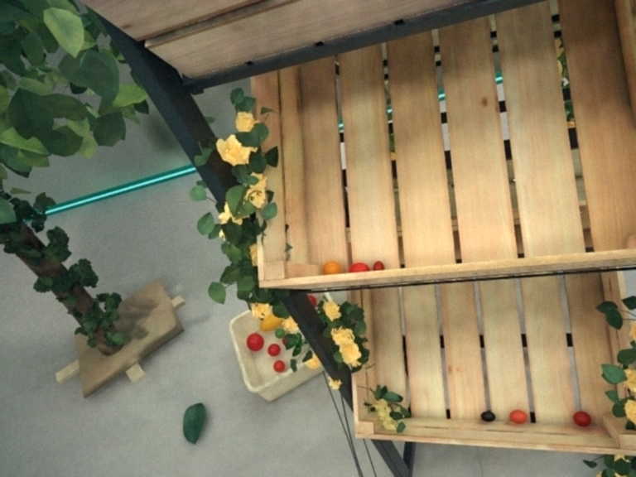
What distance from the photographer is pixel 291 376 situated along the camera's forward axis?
56.88 inches

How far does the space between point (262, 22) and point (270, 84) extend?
0.233 meters

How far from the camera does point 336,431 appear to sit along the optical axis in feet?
4.394

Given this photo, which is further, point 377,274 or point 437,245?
point 437,245

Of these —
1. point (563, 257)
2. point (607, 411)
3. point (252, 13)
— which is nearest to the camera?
point (252, 13)

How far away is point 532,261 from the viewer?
0.436 m

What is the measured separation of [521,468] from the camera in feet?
3.646

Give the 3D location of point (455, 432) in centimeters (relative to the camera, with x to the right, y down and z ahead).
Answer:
(23.3, 33.1, 78.9)

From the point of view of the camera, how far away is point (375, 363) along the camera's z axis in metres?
0.948

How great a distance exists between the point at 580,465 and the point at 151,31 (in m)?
1.233

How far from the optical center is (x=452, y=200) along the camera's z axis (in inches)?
39.03

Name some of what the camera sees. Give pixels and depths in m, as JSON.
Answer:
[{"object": "leaf", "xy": [195, 419], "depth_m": 1.534}]

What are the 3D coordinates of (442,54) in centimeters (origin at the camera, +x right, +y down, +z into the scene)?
(16.9, -25.0, 62.8)

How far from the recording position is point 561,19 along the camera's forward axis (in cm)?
57.2

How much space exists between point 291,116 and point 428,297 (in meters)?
0.466

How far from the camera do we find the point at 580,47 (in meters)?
0.560

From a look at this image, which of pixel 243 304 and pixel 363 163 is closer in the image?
pixel 363 163

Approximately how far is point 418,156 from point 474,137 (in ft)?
0.241
